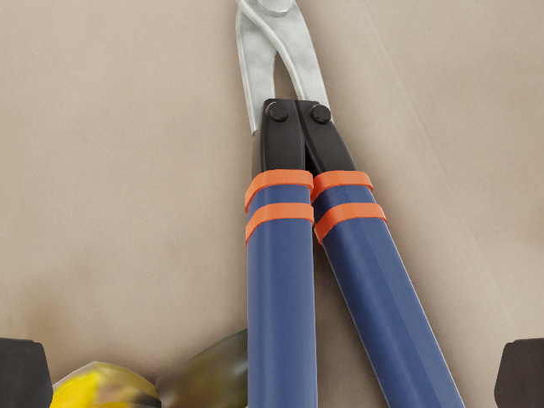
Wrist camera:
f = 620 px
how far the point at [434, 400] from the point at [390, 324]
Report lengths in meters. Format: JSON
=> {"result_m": 0.024}
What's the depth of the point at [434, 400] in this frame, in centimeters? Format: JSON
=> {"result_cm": 17.4}
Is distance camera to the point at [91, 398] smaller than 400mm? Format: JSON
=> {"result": true}
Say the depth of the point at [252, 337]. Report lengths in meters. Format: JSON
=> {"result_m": 0.177}
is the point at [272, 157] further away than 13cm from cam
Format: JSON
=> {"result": true}
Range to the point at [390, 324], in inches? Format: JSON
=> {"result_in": 7.2}
